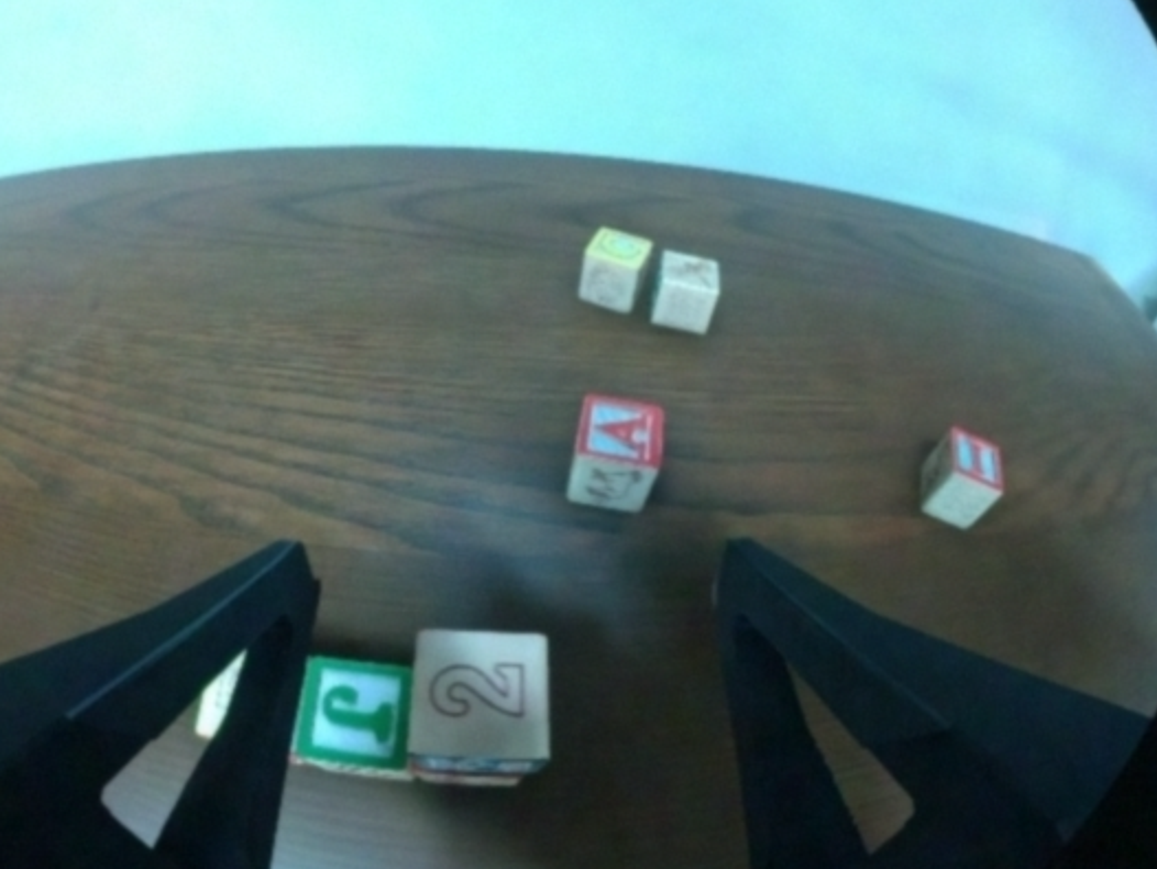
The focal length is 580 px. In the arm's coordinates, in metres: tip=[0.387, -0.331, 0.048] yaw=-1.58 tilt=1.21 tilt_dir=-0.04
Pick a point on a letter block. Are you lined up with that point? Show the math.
Letter block: at (612, 438)
Spot straight below the gripper: (505, 637)
Gap right in the image ~ 0.038 m
Gap up in the image ~ 0.084 m
Image right, in the arm's axes = (cos(yaw), sin(yaw)) = (cos(-1.58), sin(-1.58)) = (-0.009, -1.000)
Image up, in the arm's axes = (-sin(yaw), cos(yaw)) = (1.000, -0.009)
Move = gap right * image right + gap up * image up = 0.038 * (-0.009, -1.000) + 0.084 * (1.000, -0.009) = (0.084, -0.039) m
Goal = tip + move = (0.387, -0.331) + (0.084, -0.039) = (0.471, -0.370) m
Length of the move = sqrt(0.084**2 + (-0.039)**2) = 0.093 m
Lined up (within 0.02 m)? 0.093 >= 0.02, so no
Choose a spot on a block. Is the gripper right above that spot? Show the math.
Block: at (616, 273)
Spot straight below the gripper: (505, 637)
Gap right in the image ~ 0.056 m
Gap up in the image ~ 0.197 m
Image right, in the arm's axes = (cos(yaw), sin(yaw)) = (cos(-1.58), sin(-1.58)) = (-0.009, -1.000)
Image up, in the arm's axes = (-sin(yaw), cos(yaw)) = (1.000, -0.009)
Move = gap right * image right + gap up * image up = 0.056 * (-0.009, -1.000) + 0.197 * (1.000, -0.009) = (0.196, -0.058) m
Goal = tip + move = (0.387, -0.331) + (0.196, -0.058) = (0.583, -0.389) m
Length of the move = sqrt(0.196**2 + (-0.058)**2) = 0.204 m
Lined up (within 0.02 m)? 0.204 >= 0.02, so no
